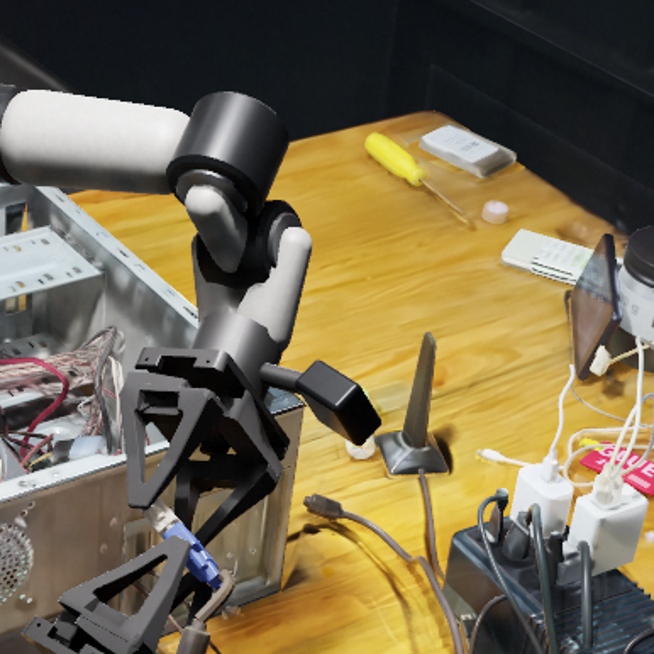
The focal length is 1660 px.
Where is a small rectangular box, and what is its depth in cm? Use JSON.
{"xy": [449, 141], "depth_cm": 190.1}
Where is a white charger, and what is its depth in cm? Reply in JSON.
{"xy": [609, 543], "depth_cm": 120.1}
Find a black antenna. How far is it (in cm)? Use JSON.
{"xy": [412, 446], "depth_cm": 142.9}
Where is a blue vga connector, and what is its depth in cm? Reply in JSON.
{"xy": [202, 558], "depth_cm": 97.1}
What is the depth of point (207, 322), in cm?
105.2
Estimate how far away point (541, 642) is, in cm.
117.3
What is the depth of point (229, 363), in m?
1.000
